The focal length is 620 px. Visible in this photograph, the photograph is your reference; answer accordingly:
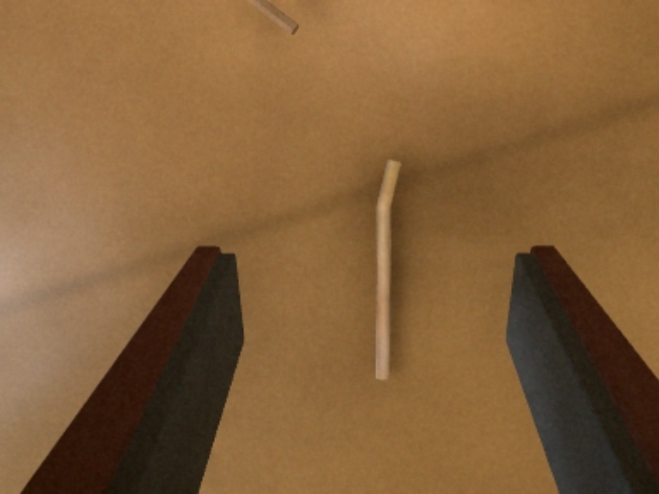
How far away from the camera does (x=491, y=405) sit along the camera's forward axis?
16.0 cm

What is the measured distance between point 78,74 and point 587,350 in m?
0.124

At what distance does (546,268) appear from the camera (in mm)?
102

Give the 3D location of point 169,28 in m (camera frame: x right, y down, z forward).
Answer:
(-0.036, -0.049, 0.141)

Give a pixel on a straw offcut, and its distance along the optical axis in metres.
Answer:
(390, 182), 0.143 metres

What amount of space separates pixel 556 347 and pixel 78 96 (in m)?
0.119

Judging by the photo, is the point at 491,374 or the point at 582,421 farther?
the point at 491,374

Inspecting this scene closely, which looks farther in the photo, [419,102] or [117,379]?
[419,102]

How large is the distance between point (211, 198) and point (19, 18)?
58mm

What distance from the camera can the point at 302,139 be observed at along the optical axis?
0.146 metres

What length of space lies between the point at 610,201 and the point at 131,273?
0.388ft

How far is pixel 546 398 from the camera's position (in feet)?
0.298

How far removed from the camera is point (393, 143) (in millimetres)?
144

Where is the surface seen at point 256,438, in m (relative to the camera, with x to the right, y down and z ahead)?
(-0.019, 0.051, 0.166)

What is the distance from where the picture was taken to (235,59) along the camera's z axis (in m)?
0.142

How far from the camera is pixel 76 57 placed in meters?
0.144

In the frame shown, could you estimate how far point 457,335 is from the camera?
15.6cm

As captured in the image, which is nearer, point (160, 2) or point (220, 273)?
point (220, 273)
